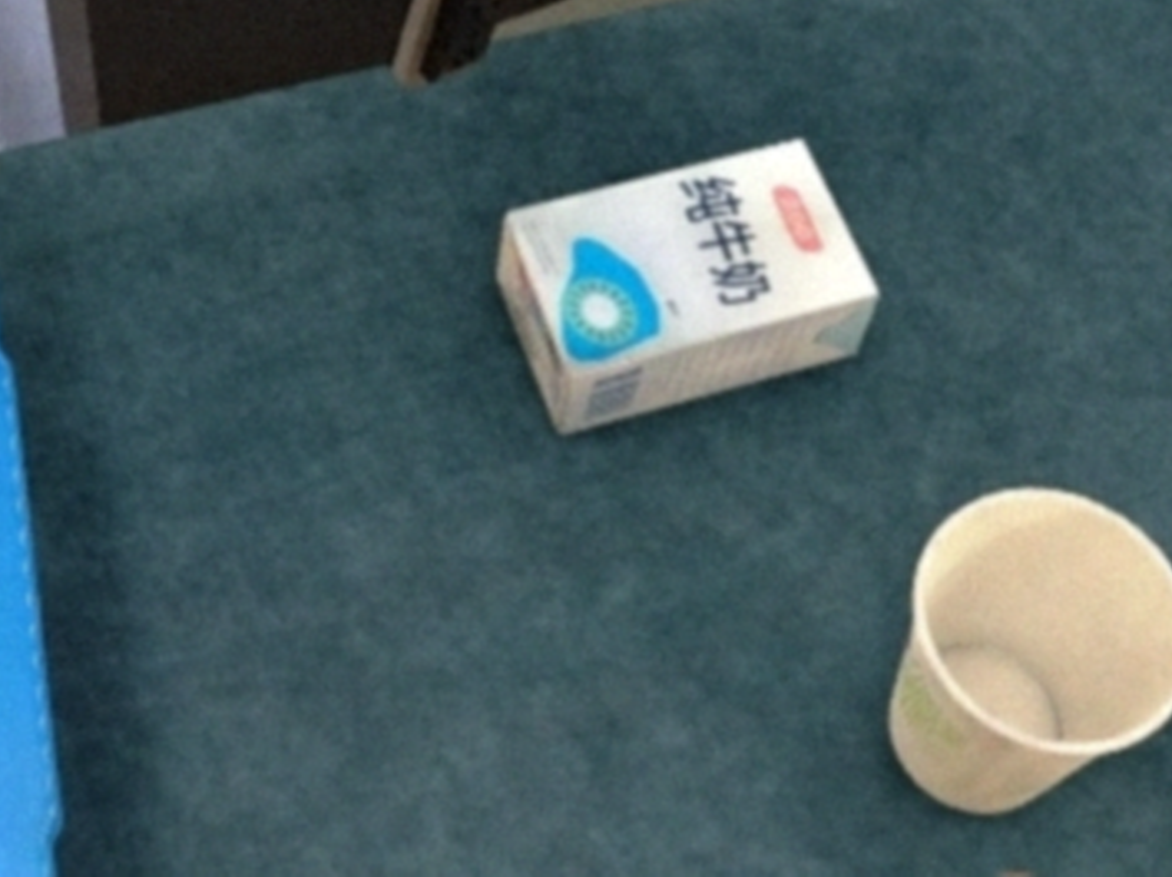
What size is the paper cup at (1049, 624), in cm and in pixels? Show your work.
Real size ≈ 9.5 cm
Edges: (891, 711), (1168, 559)
Size in pixels = sqrt((1168 - 891)^2 + (711 - 559)^2) = 316 px
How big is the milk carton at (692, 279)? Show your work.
Real size ≈ 11.3 cm
Edges: (516, 328), (850, 237)
Size in pixels = sqrt((850 - 516)^2 + (328 - 237)^2) = 346 px
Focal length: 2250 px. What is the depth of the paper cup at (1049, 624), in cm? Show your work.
Distance from the camera = focal length * real size / size in pixels = 2250 * 9.5 / 316 = 67.6 cm
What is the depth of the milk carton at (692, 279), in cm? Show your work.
Distance from the camera = focal length * real size / size in pixels = 2250 * 11.3 / 346 = 73.5 cm
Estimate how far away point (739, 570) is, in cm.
71.3
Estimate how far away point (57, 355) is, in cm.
73.8
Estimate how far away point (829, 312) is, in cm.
72.3
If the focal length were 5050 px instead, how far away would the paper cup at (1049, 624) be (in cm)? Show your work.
Distance from the camera = focal length * real size / size in pixels = 5050 * 9.5 / 316 = 151.8 cm
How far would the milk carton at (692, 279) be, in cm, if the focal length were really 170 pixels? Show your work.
Distance from the camera = focal length * real size / size in pixels = 170 * 11.3 / 346 = 5.6 cm
